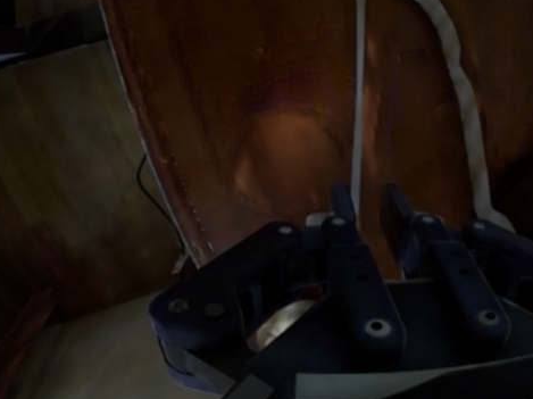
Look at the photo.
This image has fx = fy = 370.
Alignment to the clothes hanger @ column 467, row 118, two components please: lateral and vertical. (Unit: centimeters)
right 7.4 and up 3.0

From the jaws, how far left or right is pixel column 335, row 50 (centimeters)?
left 0.9

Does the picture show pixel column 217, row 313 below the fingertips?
yes

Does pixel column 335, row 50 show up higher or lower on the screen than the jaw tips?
higher

